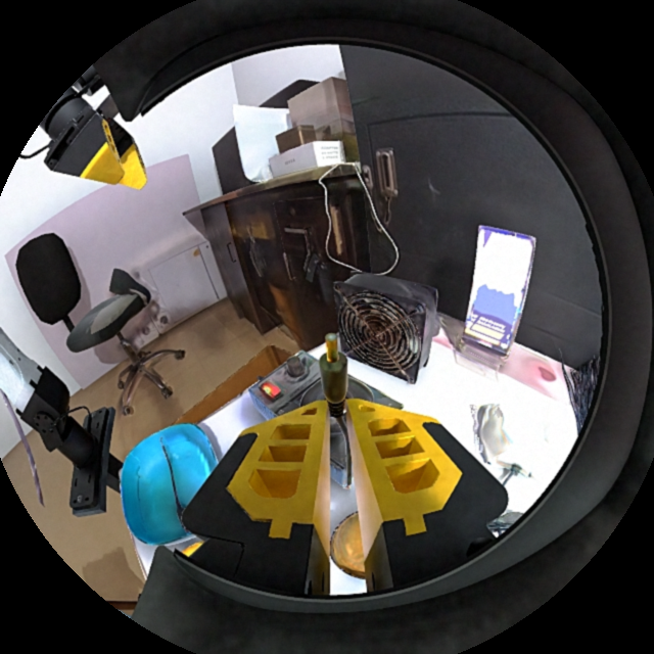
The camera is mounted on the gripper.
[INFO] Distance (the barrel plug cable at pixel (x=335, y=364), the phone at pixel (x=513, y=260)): 27.7 cm
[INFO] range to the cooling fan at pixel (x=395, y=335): 26.8 cm
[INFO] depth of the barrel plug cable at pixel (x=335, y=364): 7.0 cm
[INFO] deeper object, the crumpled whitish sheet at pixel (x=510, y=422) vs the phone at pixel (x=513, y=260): The phone
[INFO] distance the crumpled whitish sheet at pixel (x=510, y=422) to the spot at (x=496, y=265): 18.1 cm
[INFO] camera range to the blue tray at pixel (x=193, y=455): 23.7 cm
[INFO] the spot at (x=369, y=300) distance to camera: 30.3 cm
